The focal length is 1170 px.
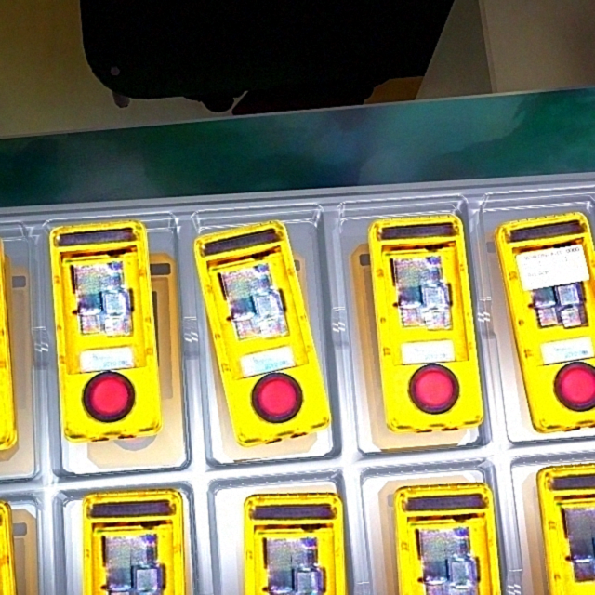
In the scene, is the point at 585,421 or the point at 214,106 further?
the point at 214,106

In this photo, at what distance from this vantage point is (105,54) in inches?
53.65

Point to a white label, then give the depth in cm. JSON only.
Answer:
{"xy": [544, 264], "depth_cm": 76.7}

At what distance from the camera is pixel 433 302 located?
0.759 m

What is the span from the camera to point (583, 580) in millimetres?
727

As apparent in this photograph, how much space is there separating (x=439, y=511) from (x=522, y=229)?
0.191m

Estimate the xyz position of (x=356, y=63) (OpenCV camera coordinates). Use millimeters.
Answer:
(69, -275, 1376)

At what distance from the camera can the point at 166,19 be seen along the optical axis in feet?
4.514

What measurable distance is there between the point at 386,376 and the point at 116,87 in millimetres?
729

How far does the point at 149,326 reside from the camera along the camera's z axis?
740 mm

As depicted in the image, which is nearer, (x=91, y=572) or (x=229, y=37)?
(x=91, y=572)

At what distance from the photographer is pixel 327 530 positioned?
0.727m

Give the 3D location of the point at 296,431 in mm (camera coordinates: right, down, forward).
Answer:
(-1, 84, 731)

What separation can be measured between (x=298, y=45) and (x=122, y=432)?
30.04 inches

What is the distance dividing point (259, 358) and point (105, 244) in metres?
0.123

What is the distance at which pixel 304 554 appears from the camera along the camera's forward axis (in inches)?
28.44

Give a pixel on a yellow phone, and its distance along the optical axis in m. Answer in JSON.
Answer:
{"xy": [420, 266], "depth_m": 0.764}

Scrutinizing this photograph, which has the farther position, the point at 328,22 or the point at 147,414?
the point at 328,22

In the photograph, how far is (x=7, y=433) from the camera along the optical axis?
2.370ft
